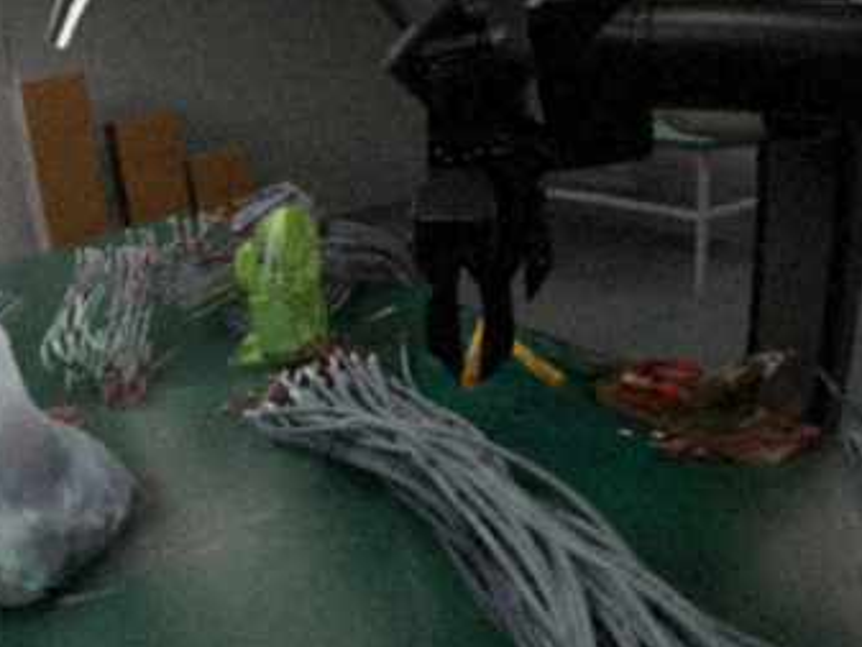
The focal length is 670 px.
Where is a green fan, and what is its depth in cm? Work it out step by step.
Position in the image: (272, 254)
Endpoints: (264, 214), (280, 362)
Apparent span = sqrt((280 - 264)**2 + (362 - 214)**2) = 149 px
Real span ~ 17.1 cm
Distance from the camera = focal length * real span / apparent span = 670 * 17.1 / 149 = 76.9 cm
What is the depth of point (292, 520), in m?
0.500
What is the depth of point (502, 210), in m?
0.458
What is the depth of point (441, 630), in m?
0.384
